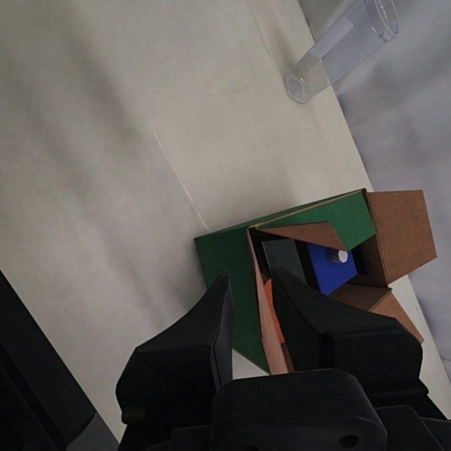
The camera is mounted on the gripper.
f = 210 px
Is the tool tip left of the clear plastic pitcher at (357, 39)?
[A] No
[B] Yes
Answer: [B] Yes
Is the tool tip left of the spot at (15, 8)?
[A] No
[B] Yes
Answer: [A] No
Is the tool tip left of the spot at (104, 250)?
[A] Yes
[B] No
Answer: [B] No
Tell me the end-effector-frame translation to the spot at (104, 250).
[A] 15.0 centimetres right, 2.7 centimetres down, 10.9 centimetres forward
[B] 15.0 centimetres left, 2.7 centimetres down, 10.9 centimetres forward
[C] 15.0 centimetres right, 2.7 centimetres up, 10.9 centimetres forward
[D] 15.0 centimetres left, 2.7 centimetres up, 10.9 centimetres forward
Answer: [B] 15.0 centimetres left, 2.7 centimetres down, 10.9 centimetres forward
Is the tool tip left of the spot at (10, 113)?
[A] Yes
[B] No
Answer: [B] No
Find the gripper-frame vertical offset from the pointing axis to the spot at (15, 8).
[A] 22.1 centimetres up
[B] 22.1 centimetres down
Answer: [A] 22.1 centimetres up
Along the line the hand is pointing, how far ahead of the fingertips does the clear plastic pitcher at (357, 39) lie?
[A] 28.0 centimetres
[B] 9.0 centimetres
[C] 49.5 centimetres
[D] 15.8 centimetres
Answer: [A] 28.0 centimetres
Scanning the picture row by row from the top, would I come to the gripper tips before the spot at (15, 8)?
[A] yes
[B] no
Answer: [B] no
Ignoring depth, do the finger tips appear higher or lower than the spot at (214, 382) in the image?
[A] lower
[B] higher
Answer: [B] higher
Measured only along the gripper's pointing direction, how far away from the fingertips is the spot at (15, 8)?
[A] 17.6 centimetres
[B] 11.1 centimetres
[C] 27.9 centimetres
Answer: [A] 17.6 centimetres
